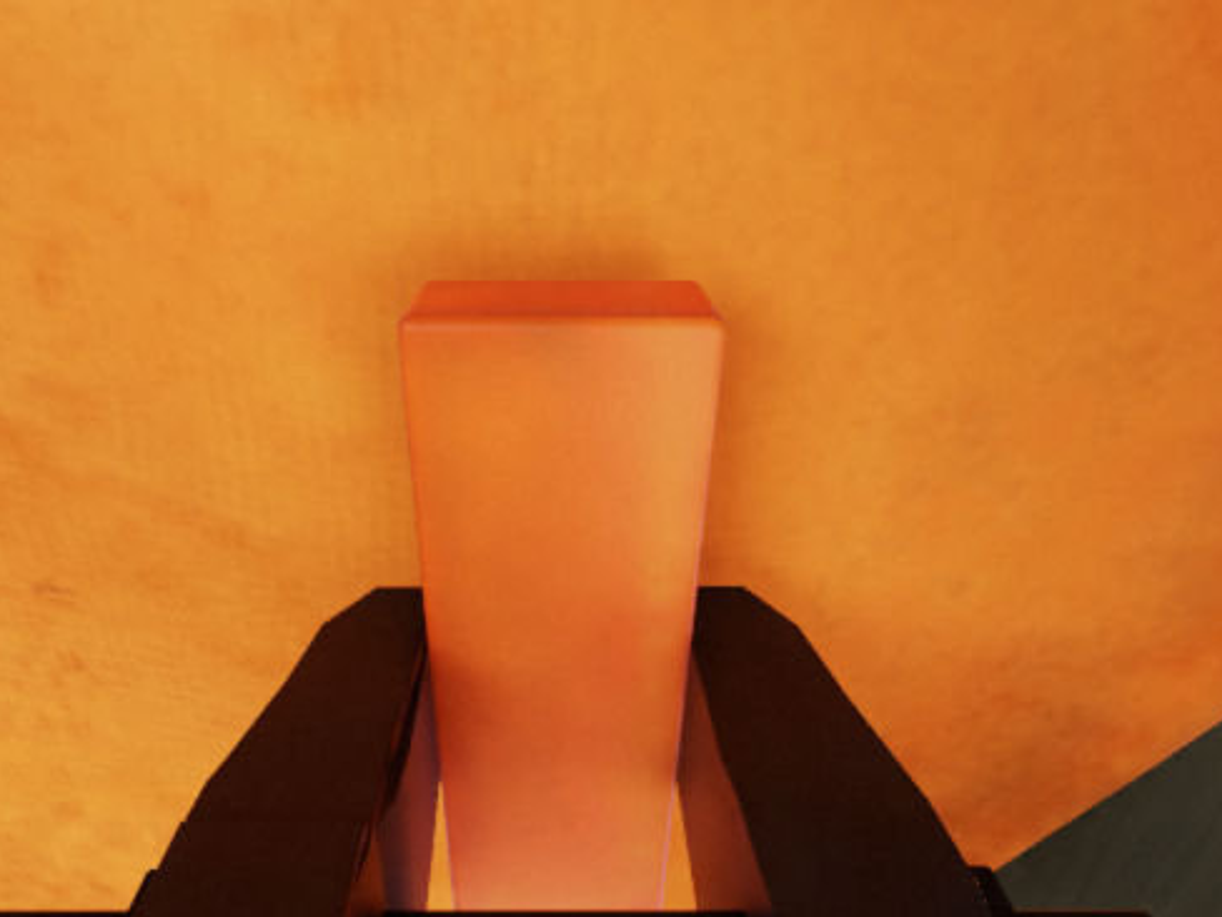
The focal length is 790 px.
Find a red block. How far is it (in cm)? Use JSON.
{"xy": [584, 372], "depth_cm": 7.1}
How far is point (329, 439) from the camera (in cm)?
10.0
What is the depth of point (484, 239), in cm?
8.7
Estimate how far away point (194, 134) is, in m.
0.083
